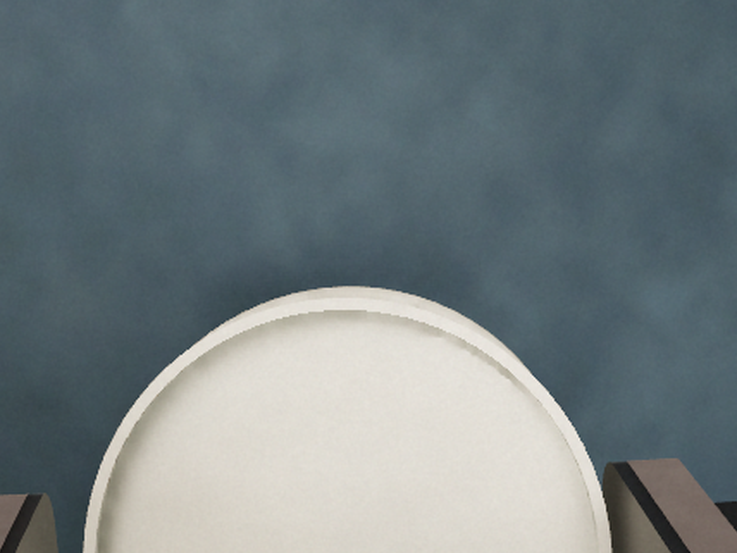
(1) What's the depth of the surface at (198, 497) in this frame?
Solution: 5.8 inches
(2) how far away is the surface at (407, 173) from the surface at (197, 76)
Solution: 1.5 inches
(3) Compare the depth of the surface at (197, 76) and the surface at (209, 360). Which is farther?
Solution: the surface at (197, 76)
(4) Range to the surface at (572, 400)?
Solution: 9.7 inches
